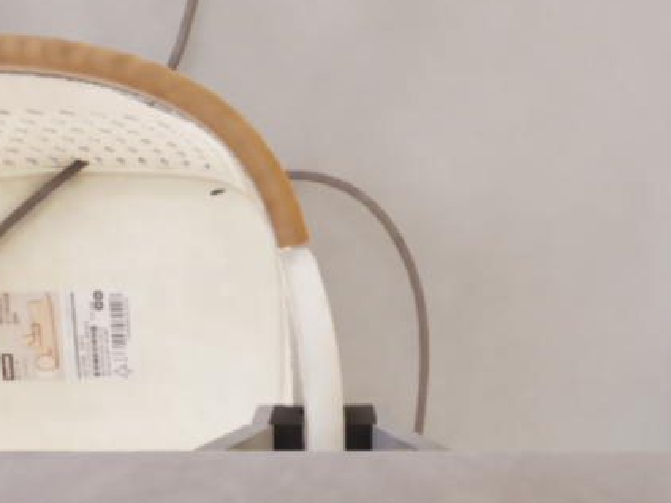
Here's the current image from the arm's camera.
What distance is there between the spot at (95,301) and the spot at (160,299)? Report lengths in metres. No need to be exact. 0.04 metres.
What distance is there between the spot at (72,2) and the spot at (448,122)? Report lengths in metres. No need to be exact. 0.22 metres.
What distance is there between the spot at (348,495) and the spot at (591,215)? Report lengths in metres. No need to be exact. 0.26 metres.
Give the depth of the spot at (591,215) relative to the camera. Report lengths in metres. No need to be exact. 0.30 metres.
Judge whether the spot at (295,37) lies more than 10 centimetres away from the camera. Yes.
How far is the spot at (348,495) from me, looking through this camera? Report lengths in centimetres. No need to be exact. 9 centimetres.
